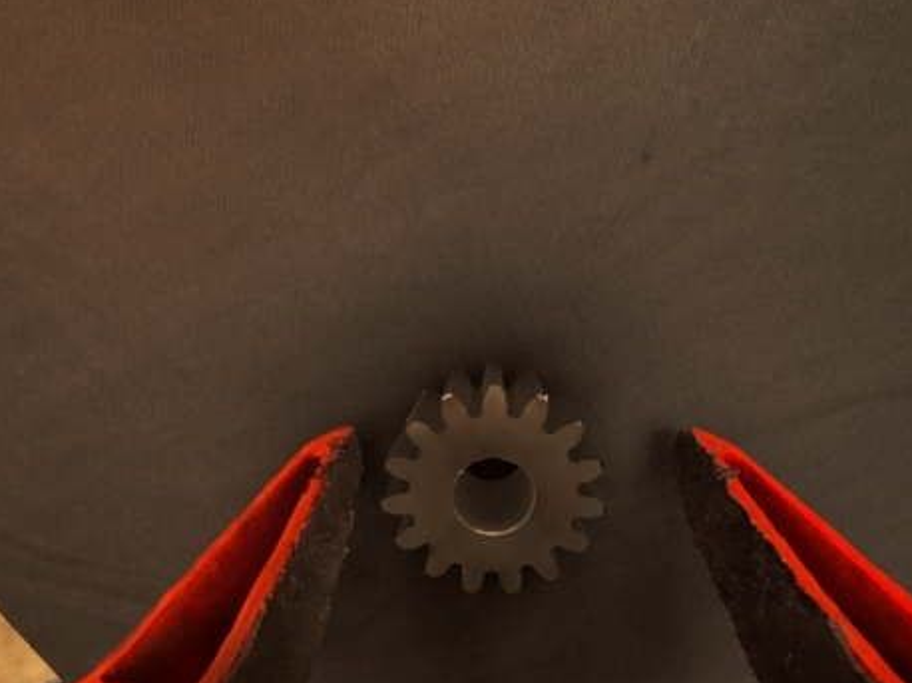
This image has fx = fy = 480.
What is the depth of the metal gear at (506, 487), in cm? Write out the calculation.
Physical size ~ 4.1 cm
Opposite edges: (400, 430), (585, 530)
Size in the image = sqrt((585 - 400)**2 + (530 - 430)**2) = 210 px
Distance from the camera = focal length * physical size / size in the image = 480 * 4.1 / 210 = 9.4 cm
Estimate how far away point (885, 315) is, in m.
0.105
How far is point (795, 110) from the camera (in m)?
0.096
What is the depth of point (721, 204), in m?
0.100
